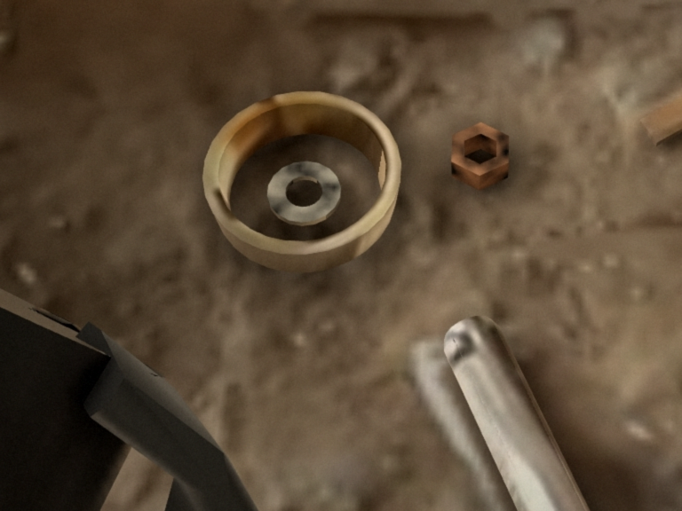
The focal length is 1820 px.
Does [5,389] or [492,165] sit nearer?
[5,389]

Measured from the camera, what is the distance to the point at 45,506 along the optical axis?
0.145 m

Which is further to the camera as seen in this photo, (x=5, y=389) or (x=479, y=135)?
(x=479, y=135)

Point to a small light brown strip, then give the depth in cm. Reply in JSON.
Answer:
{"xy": [671, 117], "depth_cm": 42.3}

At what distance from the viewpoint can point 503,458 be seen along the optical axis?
1.212 feet

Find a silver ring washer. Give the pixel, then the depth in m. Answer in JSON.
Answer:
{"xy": [332, 190], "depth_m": 0.418}

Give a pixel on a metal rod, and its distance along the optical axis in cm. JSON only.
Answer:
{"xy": [531, 462], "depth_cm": 36.5}

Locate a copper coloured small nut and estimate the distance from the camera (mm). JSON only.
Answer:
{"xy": [483, 178], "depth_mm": 415}

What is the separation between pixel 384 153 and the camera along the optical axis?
1.354 feet

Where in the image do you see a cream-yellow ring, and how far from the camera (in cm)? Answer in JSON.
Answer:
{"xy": [232, 153], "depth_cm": 42.0}

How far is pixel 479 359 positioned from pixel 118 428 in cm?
24.0

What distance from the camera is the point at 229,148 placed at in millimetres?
418

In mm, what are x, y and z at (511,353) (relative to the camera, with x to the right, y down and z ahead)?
(36, 21, 384)

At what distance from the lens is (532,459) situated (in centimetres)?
36.5

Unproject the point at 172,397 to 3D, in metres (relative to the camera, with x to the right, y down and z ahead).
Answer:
(-0.014, 0.012, 0.152)

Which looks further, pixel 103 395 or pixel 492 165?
pixel 492 165

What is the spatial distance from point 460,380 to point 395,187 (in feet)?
0.164

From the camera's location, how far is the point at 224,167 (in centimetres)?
41.7

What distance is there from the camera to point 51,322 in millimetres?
159

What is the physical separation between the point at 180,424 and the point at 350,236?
25.5 centimetres

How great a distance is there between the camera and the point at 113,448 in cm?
15.2

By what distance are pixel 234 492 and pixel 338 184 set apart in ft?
0.880
